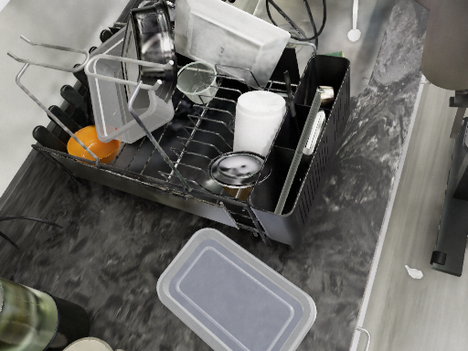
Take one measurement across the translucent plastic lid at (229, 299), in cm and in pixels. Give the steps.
True span ≈ 23.3 cm
Edges: (173, 259), (296, 347)
Span in pixels = sqrt((296 - 173)^2 + (347 - 259)^2) = 151 px
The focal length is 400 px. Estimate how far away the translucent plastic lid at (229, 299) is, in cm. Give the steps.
Depth = focal length * true span / span in pixels = 400 * 23.3 / 151 = 61.7 cm
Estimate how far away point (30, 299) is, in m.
0.544
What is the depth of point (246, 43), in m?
0.620
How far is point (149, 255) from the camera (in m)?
0.693
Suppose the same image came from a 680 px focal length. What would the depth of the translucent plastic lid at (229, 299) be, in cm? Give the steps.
Depth = focal length * true span / span in pixels = 680 * 23.3 / 151 = 104.9 cm
